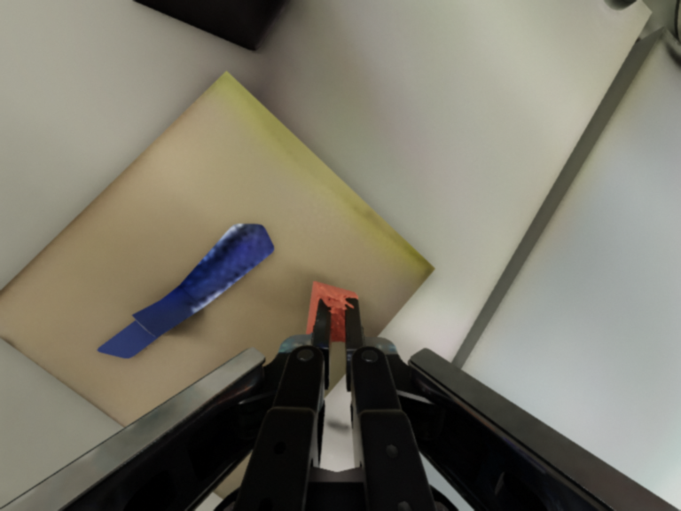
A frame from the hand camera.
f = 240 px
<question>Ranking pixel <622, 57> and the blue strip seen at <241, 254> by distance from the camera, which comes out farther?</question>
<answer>Pixel <622, 57>.</answer>
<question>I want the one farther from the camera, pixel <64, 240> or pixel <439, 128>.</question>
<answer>Pixel <439, 128>.</answer>
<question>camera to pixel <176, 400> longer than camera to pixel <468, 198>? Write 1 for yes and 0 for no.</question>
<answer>0</answer>
